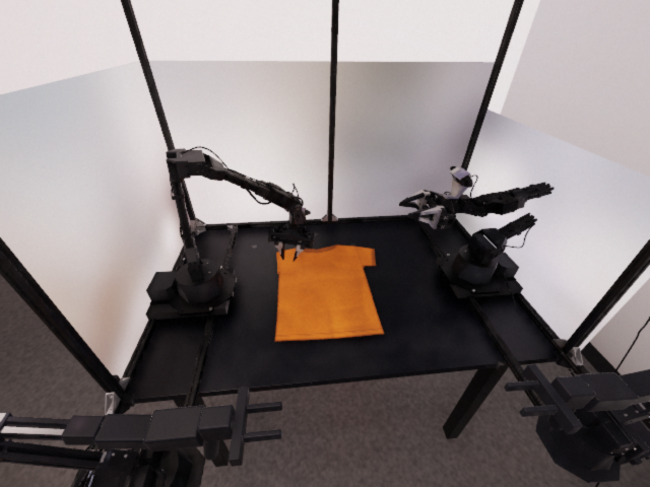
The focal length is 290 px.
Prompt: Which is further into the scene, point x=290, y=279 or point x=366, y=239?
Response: point x=366, y=239

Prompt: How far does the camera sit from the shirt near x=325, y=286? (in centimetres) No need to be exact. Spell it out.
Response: one hundred one centimetres

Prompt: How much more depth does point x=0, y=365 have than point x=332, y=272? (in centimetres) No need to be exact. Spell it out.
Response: forty-eight centimetres

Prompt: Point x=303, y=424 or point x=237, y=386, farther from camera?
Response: point x=303, y=424

